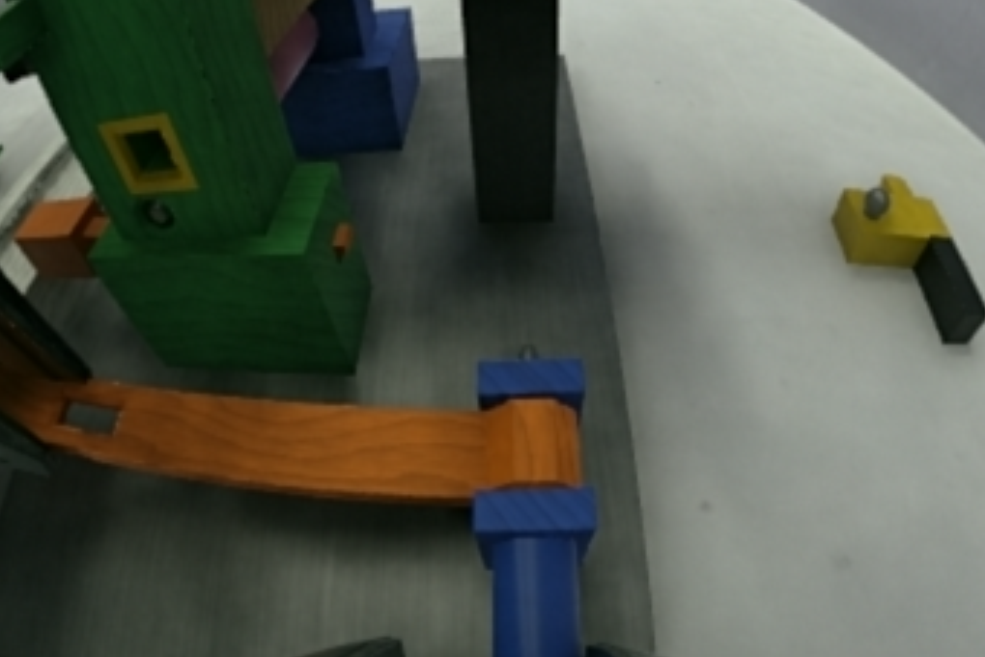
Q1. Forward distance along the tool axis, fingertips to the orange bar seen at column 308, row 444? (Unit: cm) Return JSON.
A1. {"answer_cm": 2.6}

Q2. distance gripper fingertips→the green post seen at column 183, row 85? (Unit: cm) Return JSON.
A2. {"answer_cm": 10.7}

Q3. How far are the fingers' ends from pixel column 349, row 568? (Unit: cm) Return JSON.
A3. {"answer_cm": 4.2}

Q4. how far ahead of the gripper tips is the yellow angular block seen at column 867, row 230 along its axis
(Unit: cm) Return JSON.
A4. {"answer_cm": 9.3}

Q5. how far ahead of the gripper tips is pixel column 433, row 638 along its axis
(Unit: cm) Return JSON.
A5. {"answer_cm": 1.4}

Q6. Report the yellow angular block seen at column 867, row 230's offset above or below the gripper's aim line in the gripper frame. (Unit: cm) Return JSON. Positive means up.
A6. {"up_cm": 5.5}

